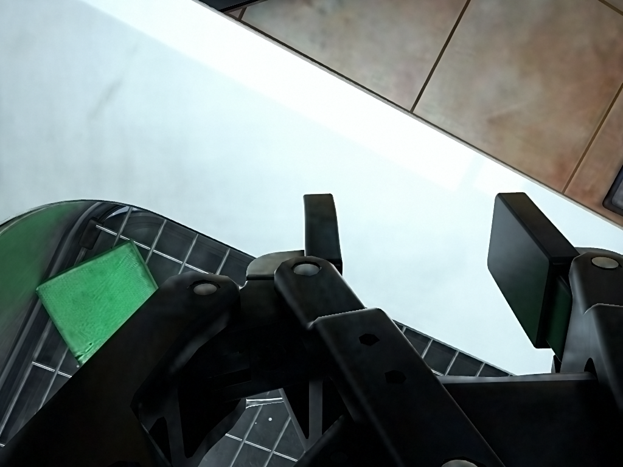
Is the gap between the camera and the spot at pixel (x=517, y=169) smaller than 0.6 m? Answer: no
distance camera the spot at pixel (x=154, y=357)
(in m) Answer: Depth: 0.098 m.
Going by depth from the camera, is the spot at pixel (x=154, y=334) the nearer one relative to the spot at pixel (x=558, y=109)? Answer: yes
